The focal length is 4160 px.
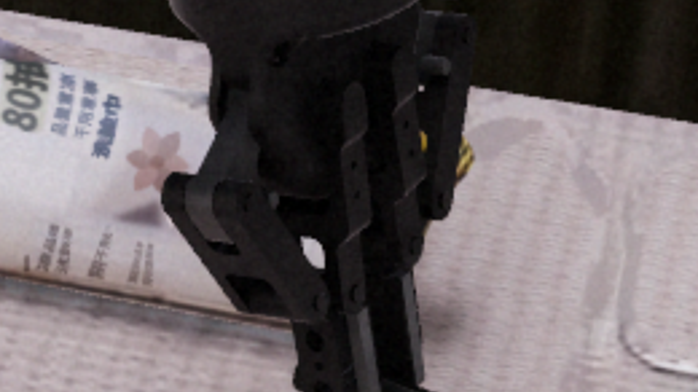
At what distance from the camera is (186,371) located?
1317mm

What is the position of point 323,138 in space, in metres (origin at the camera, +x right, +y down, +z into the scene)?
(-0.007, -0.016, 1.132)

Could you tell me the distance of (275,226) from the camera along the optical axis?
1.117 meters

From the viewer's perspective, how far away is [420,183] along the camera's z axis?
46.74 inches

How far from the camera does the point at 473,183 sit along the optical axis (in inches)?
56.18

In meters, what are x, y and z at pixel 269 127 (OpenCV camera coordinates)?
(-0.021, -0.018, 1.114)

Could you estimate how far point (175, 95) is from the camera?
1333 millimetres

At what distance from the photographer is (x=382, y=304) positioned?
3.882 feet

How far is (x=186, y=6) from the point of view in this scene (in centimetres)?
111.9

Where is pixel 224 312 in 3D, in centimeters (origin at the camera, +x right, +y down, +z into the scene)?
(-4.0, 3.7, 132.9)

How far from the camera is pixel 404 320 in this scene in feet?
3.876

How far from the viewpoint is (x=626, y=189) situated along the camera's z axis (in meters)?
1.432
